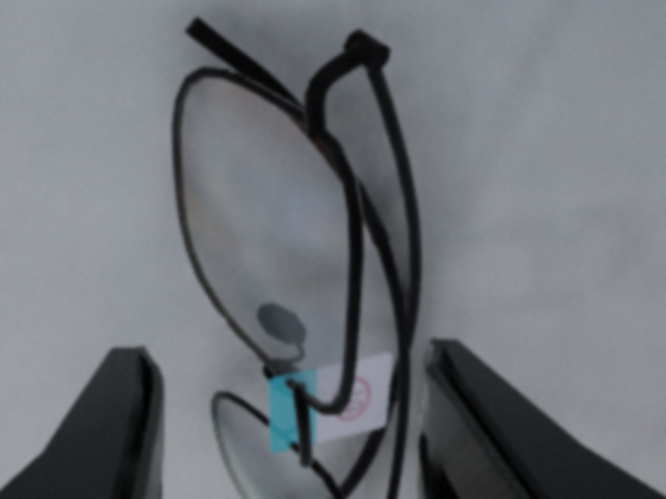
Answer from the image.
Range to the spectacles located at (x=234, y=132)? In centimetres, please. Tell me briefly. Approximately 16.4cm.
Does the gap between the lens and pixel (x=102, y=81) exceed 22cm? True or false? false
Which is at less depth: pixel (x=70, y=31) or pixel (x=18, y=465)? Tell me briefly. pixel (x=70, y=31)
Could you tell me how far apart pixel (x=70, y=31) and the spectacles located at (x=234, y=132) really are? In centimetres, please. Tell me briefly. Approximately 2.6cm.
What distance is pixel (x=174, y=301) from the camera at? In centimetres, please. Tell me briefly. It's 20.5cm away.
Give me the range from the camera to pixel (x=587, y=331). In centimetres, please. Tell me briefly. 21.1cm from the camera.
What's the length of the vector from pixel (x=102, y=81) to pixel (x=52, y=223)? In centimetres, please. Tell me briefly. approx 3.0cm
